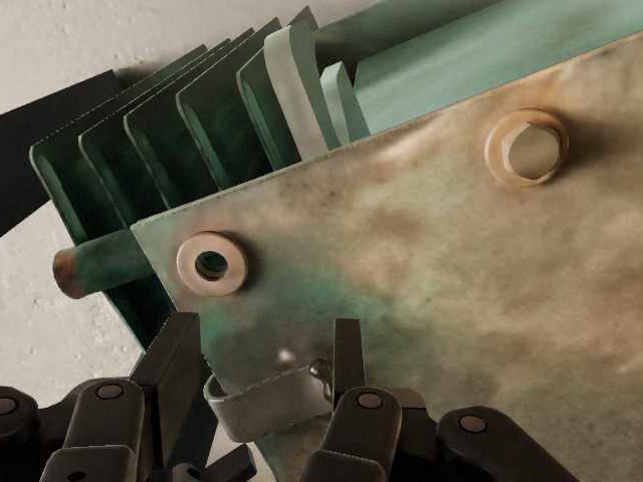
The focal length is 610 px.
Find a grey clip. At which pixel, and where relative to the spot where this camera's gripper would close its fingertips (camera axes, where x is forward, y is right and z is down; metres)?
[290, 394], offset (0.055, 0.004, 0.026)

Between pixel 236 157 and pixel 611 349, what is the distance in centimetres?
42.2

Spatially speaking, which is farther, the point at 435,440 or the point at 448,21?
the point at 448,21

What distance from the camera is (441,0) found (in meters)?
0.62

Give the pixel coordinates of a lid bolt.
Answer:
(519, 156)

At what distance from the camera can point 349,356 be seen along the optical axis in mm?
137

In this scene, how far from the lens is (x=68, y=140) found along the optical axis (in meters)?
0.58

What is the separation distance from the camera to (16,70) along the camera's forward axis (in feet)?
4.07

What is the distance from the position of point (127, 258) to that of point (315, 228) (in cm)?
37.6

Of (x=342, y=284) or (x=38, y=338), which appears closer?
(x=342, y=284)

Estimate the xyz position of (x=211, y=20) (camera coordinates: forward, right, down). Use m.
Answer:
(1.169, -0.211, -0.423)

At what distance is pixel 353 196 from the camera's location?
190mm

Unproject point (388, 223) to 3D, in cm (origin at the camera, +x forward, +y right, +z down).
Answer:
(19.3, 2.1, -0.6)

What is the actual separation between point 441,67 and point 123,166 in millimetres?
293

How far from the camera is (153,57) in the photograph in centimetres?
120.8

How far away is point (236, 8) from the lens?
115.6 centimetres

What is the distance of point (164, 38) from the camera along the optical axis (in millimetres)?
1191

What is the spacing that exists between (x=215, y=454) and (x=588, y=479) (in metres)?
1.56

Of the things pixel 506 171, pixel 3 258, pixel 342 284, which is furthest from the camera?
pixel 3 258
